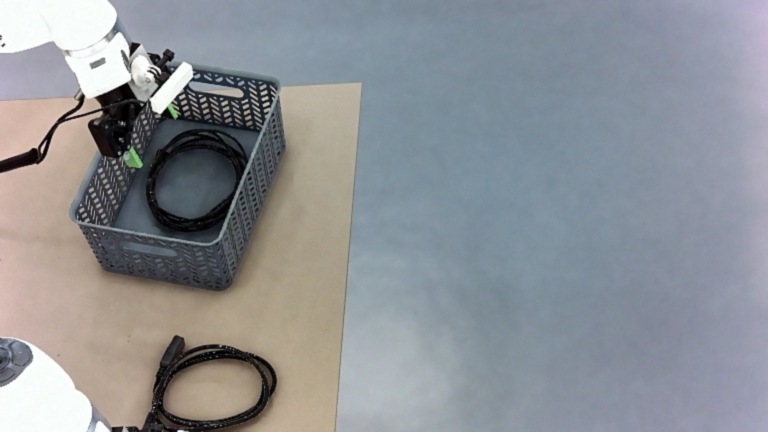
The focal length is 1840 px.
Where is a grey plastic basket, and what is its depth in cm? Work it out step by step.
Position in the image: (148, 255)
Edges: (139, 277), (221, 67)
Span in the image = √((221 − 139)² + (277 − 67)²) = 225 px
Real span ≈ 32.8 cm
Depth = focal length × real span / span in the image = 1840 × 32.8 / 225 = 268.2 cm
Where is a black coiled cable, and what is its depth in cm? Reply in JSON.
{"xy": [173, 350], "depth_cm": 250.5}
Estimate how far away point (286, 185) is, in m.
2.69
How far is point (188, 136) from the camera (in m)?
2.72
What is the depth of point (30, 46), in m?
2.33
